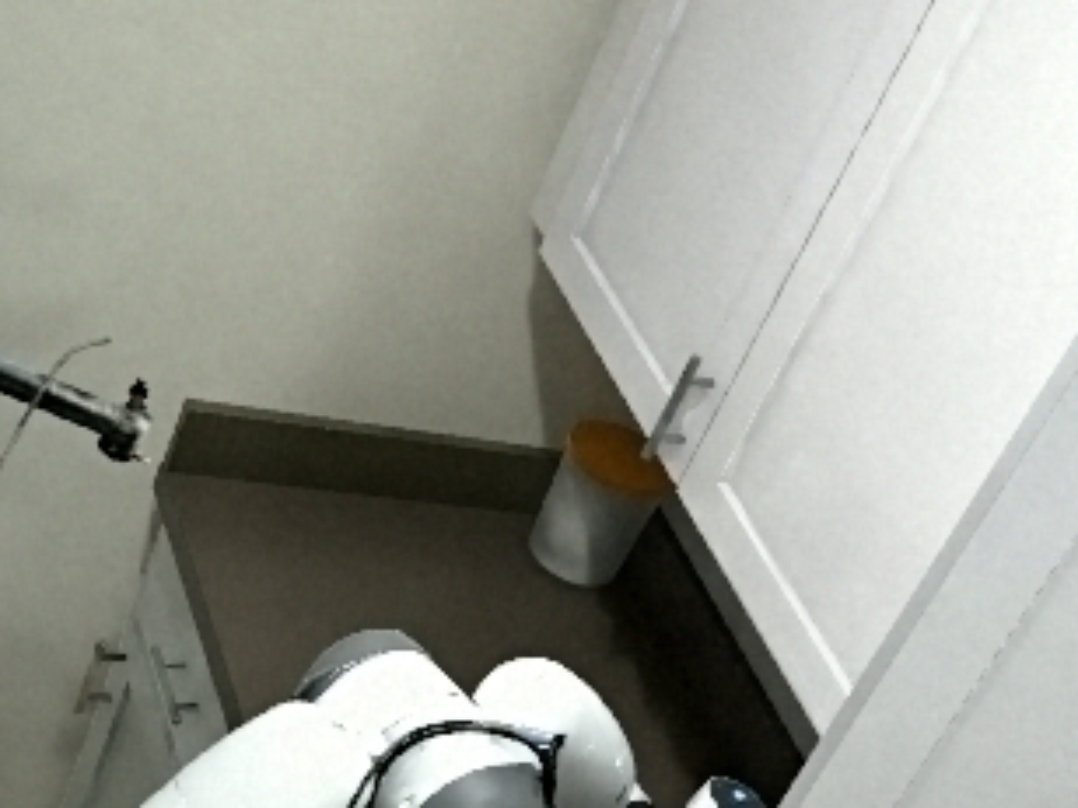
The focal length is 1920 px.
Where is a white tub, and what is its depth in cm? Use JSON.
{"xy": [593, 466], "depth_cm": 251.5}
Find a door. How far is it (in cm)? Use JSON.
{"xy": [684, 236], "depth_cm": 206.5}
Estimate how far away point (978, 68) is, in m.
1.694
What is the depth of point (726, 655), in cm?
248.7
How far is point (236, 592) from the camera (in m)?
2.275
